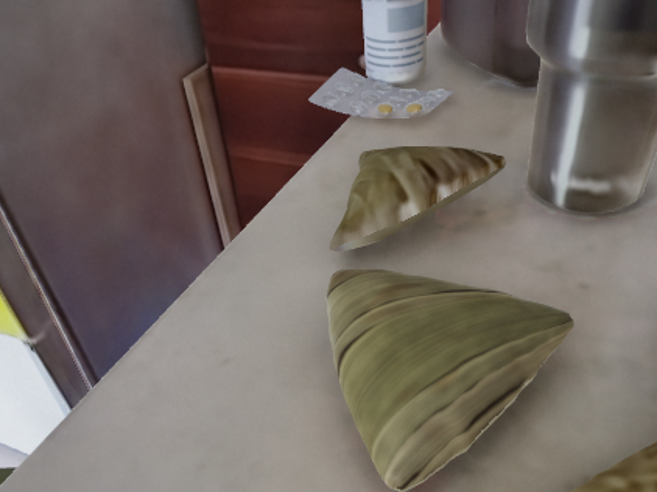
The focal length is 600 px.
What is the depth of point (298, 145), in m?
1.093
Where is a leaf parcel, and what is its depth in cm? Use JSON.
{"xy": [408, 192], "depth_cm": 32.9}
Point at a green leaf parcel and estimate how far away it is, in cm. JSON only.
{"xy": [447, 386], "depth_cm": 22.2}
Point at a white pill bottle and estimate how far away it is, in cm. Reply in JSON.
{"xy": [405, 28], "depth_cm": 50.3}
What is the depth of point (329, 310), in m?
0.272
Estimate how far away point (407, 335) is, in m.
0.235
